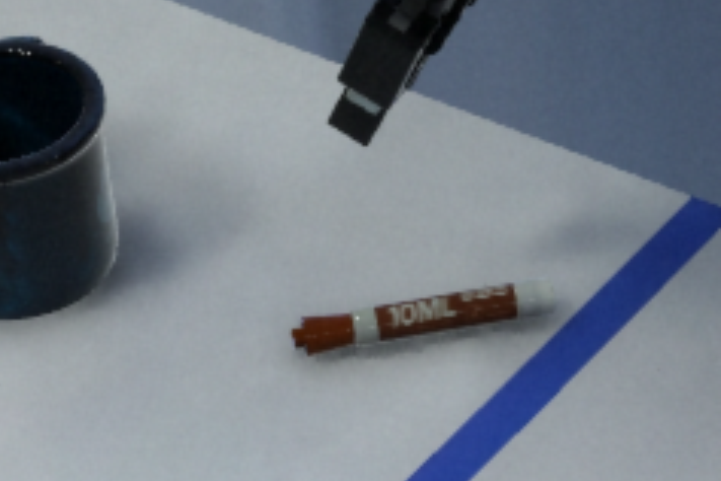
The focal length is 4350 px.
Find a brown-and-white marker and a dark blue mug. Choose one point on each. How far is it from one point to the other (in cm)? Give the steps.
Brown-and-white marker: pixel (369, 330), depth ≈ 198.8 cm
Dark blue mug: pixel (10, 184), depth ≈ 198.8 cm
Difference in the image plane ≈ 17.7 cm
Depth difference = 198.8 - 198.8 = 0.0 cm
Distance = √(difference in the image plane² + depth difference²) = √(17.7² + 0.0²) = 17.7 cm
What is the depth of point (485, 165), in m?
2.09
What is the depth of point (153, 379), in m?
2.00
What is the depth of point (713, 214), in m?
2.04
